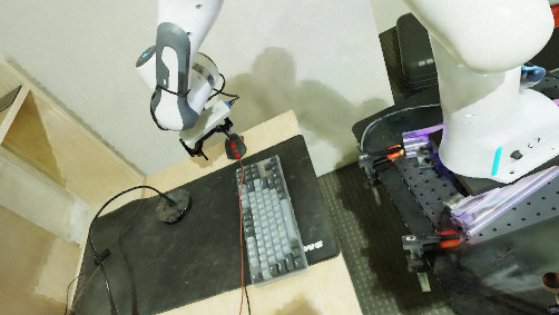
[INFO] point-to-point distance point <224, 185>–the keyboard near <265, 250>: 29.8 centimeters
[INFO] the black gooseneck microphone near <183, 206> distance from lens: 103.2 centimeters
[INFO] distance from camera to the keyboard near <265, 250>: 81.8 centimeters
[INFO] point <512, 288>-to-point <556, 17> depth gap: 100.5 centimeters
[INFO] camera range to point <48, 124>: 96.7 centimeters
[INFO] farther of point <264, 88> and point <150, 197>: point <264, 88>
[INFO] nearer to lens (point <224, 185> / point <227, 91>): point <224, 185>
